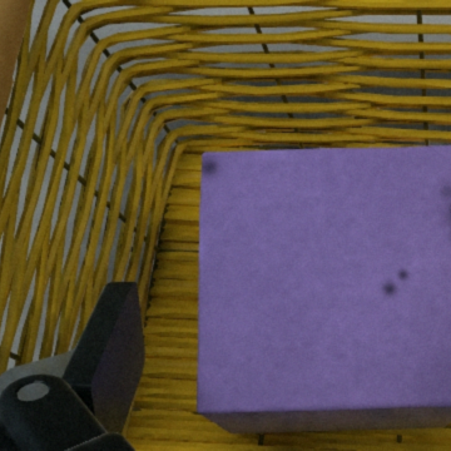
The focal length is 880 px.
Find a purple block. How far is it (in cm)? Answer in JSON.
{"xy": [351, 291], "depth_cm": 18.9}
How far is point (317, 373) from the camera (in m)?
0.183
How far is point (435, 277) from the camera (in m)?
0.189
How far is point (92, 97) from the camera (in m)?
0.231
